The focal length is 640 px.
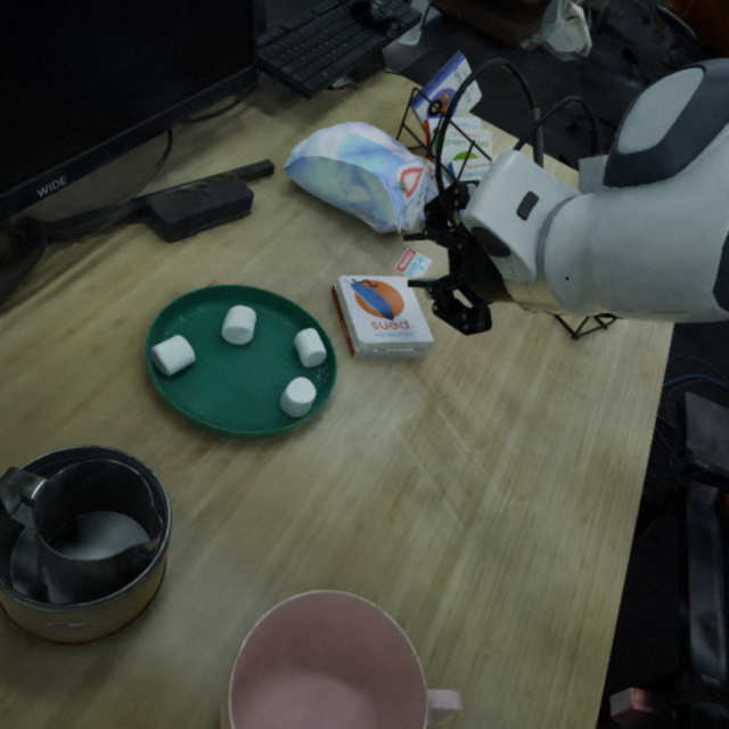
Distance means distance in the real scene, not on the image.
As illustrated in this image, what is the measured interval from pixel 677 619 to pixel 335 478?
1.28 m

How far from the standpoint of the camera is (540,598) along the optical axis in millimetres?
577

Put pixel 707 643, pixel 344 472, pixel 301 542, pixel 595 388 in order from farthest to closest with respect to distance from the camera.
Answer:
1. pixel 595 388
2. pixel 707 643
3. pixel 344 472
4. pixel 301 542

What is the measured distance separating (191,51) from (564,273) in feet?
1.72

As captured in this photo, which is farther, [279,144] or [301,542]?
[279,144]

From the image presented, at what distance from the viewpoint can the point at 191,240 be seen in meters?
0.73

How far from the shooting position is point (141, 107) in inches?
26.94

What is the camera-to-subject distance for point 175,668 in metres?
0.46

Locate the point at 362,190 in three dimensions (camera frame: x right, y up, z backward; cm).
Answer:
(-0.2, 21.1, -77.7)

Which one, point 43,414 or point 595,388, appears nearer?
point 43,414

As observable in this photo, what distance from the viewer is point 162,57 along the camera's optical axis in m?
0.68

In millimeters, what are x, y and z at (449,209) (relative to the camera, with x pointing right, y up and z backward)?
(69, 126, -520)

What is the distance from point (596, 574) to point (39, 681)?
475 millimetres

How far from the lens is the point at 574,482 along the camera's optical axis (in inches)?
26.52

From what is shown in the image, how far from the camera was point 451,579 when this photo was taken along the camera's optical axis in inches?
22.21

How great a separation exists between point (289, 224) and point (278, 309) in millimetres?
157

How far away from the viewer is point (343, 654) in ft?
1.59

